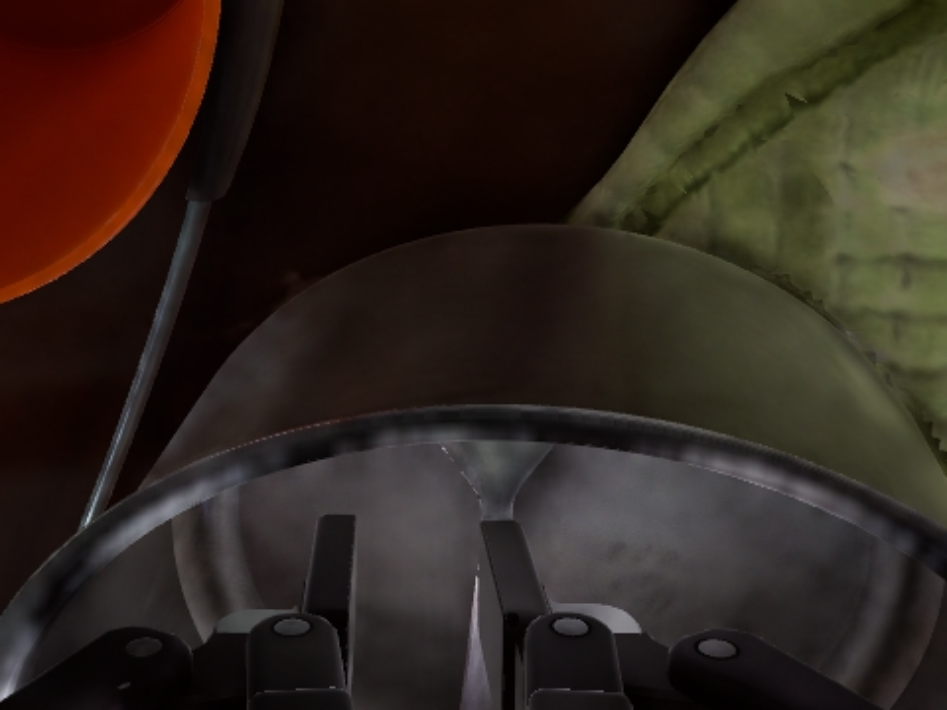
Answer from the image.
### is point (565, 66) on the gripper's right side
Answer yes or no.
Yes.

### Would moving the gripper 3 inches in its pointing direction leave it still before point (70, 462)? Answer yes or no.
No.

### Gripper needs to go left or right to reach point (70, 462)?
left

